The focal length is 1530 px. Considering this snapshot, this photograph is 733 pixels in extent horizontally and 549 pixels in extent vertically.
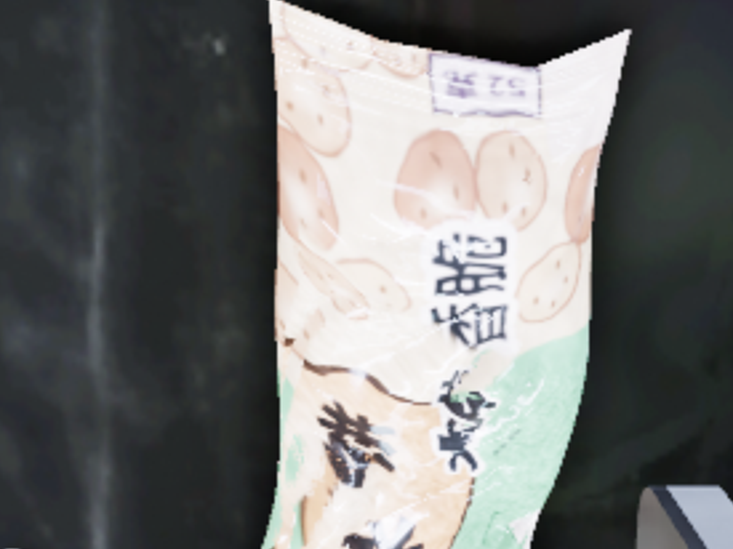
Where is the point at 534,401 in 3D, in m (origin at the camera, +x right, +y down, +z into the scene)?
(0.045, 0.034, 0.414)

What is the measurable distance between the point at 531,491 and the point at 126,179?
14.4cm

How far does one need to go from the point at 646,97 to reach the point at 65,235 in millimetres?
167

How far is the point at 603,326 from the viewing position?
1.470ft

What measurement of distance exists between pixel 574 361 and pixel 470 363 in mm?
31

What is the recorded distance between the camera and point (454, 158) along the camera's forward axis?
39.8 centimetres

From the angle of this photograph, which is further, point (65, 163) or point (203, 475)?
point (203, 475)

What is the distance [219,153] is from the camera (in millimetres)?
424

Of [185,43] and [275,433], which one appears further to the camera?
[275,433]

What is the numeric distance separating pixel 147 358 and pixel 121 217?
42mm

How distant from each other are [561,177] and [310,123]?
67mm

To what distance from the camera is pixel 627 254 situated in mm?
442

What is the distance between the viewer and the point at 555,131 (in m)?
0.41

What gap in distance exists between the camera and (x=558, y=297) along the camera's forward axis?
16.11 inches

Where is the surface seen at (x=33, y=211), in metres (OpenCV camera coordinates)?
(-0.093, -0.017, 0.424)

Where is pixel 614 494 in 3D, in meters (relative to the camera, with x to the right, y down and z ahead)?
(0.074, 0.065, 0.463)

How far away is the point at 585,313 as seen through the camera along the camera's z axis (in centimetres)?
42.0

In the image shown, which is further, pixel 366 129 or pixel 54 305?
pixel 54 305

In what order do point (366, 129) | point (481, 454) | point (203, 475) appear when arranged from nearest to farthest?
point (366, 129)
point (481, 454)
point (203, 475)

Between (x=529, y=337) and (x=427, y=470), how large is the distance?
0.153ft

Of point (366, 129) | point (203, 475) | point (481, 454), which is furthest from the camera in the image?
point (203, 475)

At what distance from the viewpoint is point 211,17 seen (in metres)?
0.41

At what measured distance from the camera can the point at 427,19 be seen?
0.42 m
